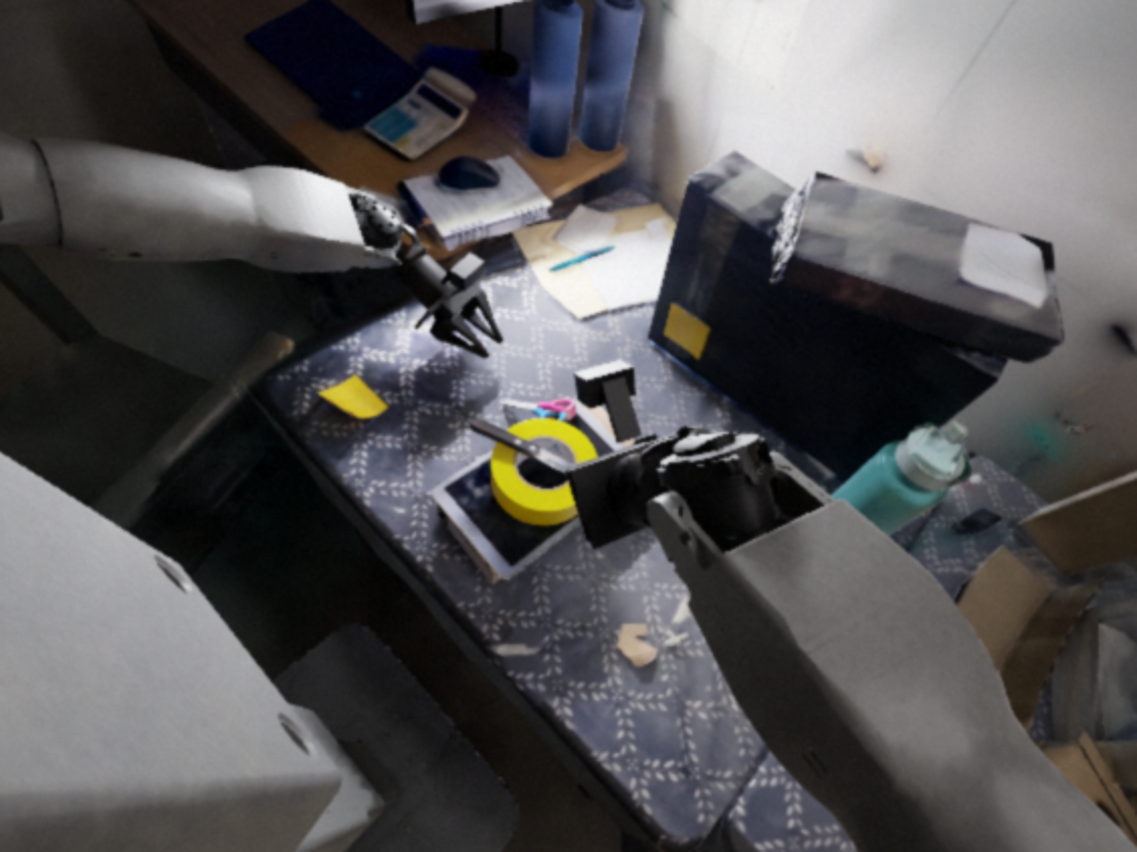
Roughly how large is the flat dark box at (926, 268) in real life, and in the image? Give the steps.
Actual span ≈ 30.9 cm
Edge pixels: (779, 223), (1060, 310)
Apparent span = sqrt((1060 - 779)^2 + (310 - 223)^2) = 294 px
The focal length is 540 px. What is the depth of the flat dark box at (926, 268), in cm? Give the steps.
Depth = focal length * actual span / apparent span = 540 * 30.9 / 294 = 56.8 cm
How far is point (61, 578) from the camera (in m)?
0.182
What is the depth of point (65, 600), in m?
0.173
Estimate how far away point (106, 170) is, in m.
0.491
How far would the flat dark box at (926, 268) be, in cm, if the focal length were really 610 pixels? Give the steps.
Depth = focal length * actual span / apparent span = 610 * 30.9 / 294 = 64.1 cm
